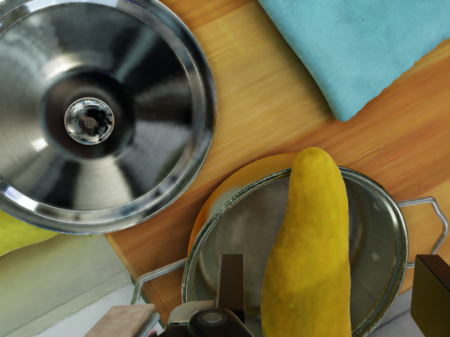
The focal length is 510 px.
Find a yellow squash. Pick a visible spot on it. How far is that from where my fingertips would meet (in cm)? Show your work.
Where the fingertips would meet: at (325, 274), depth ≈ 16.7 cm
Yellow squash: at (312, 243), depth ≈ 18.2 cm
Ahead = object depth − fingertip depth = 18.2 − 16.7 = 1.5 cm
Right of the fingertips ≈ -0.2 cm
Down from the fingertips ≈ -0.8 cm
Total distance = √(ahead² + right² + down²) = √(1.5² + (-0.2)² + (-0.8)²) = 1.7 cm
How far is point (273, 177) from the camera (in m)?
0.19
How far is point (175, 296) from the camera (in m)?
0.23
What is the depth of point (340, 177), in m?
0.18
